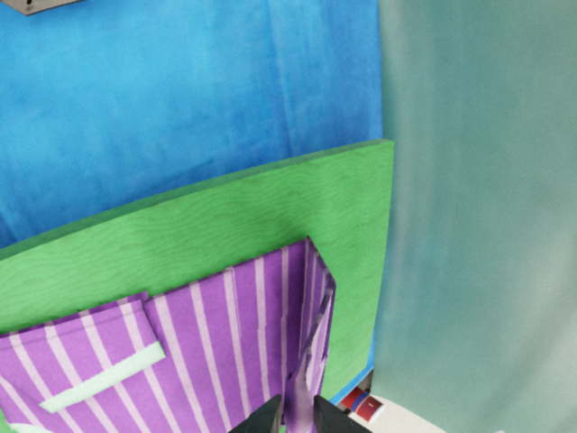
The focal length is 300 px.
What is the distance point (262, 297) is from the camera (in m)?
0.237

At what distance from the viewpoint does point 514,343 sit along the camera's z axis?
1.289ft

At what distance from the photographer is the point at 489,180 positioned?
1.158 feet

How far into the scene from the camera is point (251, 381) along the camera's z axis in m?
0.261

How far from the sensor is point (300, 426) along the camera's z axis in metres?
0.126

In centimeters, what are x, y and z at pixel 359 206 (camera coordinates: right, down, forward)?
(7.3, -1.1, 30.2)

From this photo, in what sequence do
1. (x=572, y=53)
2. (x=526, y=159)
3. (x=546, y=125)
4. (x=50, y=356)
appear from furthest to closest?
(x=526, y=159)
(x=546, y=125)
(x=572, y=53)
(x=50, y=356)

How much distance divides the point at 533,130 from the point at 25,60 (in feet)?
1.712

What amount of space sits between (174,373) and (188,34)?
278mm

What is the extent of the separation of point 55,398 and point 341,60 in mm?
445

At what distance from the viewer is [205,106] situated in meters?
0.248

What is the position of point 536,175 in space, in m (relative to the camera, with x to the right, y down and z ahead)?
(0.329, -0.054, 0.294)

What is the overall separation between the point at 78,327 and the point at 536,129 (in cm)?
49.1

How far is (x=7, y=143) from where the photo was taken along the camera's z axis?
0.470ft

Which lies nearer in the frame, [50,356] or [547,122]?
[50,356]

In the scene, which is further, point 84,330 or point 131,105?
point 131,105

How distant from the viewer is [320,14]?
29.6 centimetres
